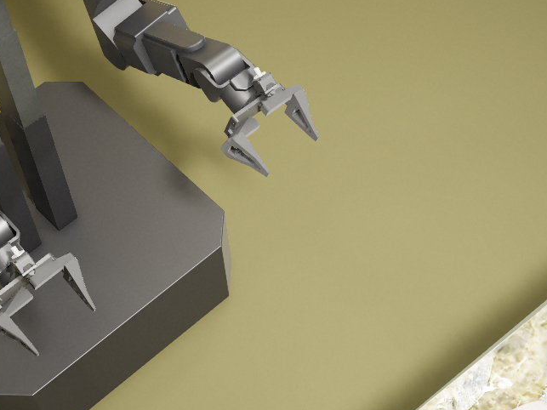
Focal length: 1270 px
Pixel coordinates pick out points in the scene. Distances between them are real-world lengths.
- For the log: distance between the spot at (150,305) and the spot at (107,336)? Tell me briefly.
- About 0.11 meters.
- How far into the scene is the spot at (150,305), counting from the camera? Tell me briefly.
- 2.54 meters from the camera.
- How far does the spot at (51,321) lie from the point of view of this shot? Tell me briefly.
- About 2.51 meters from the camera.
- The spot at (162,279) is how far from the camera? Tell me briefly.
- 2.56 meters from the camera.
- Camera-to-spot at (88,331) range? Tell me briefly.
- About 2.50 meters from the camera.
